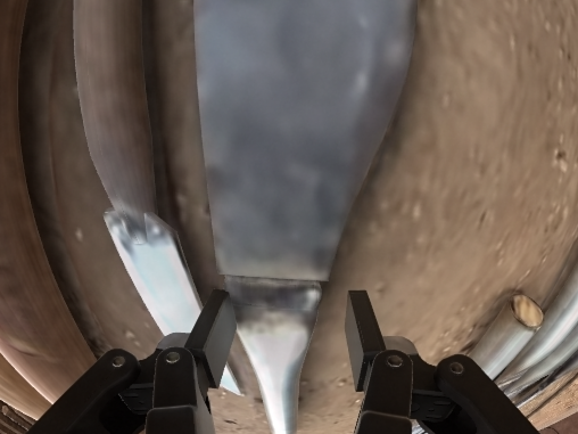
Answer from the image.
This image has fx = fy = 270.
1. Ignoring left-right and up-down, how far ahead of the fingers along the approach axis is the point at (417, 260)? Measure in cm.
1.4 cm
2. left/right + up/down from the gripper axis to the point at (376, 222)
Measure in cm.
right by 3.7 cm, up by 3.6 cm
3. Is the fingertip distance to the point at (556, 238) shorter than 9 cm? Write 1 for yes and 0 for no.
0
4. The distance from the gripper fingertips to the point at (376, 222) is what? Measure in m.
0.052 m
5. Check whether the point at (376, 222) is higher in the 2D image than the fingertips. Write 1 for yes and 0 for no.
1
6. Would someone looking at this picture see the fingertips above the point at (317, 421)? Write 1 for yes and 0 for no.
1
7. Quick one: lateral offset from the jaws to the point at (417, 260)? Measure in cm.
right by 6.3 cm
